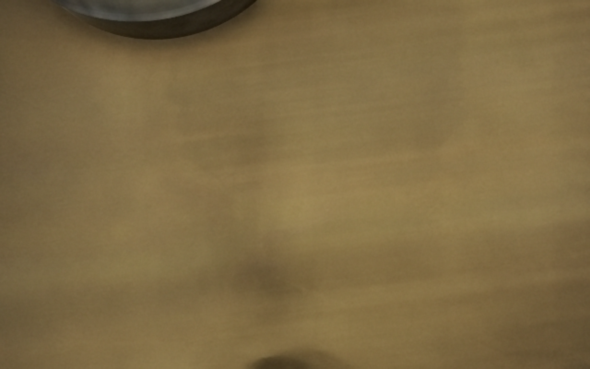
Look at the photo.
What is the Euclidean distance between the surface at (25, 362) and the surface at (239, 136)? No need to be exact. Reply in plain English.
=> They're about 13cm apart.
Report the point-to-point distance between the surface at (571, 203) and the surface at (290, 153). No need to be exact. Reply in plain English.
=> About 12cm.
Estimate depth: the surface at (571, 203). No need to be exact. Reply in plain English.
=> I'd say 24cm.
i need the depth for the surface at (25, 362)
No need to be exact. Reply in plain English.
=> Looks like 24cm.
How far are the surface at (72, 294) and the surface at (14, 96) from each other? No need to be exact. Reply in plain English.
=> About 10cm, straight-line.
